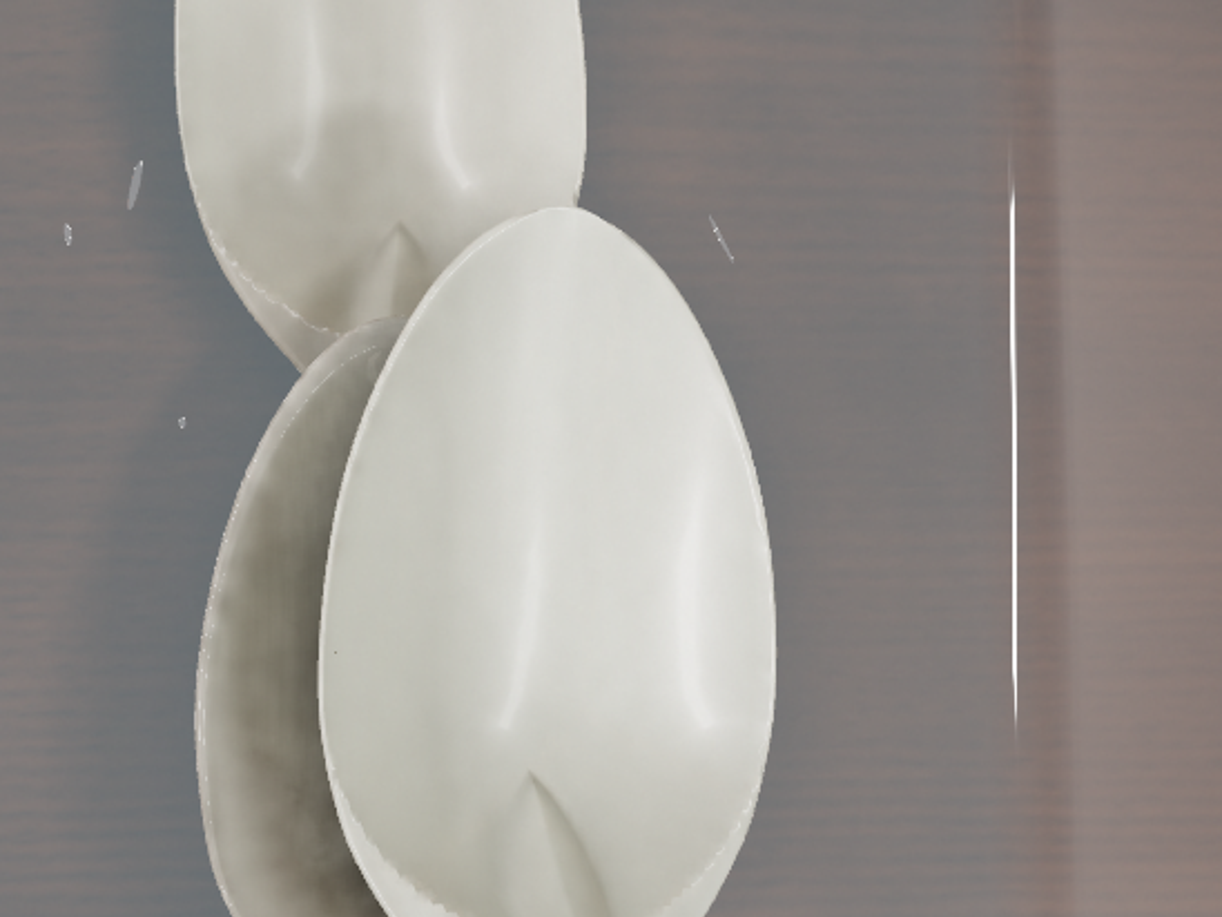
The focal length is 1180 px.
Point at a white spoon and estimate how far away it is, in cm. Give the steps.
Pixel: (571, 596)
Endpoints: (321, 732), (771, 732)
Apparent size = 771 - 321 = 450 px
True size ≈ 3.6 cm
Depth = focal length · true size / apparent size = 1180 · 3.6 / 450 = 9.4 cm
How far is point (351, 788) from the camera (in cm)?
8.4
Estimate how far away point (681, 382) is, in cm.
9.8
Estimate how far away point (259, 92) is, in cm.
11.1
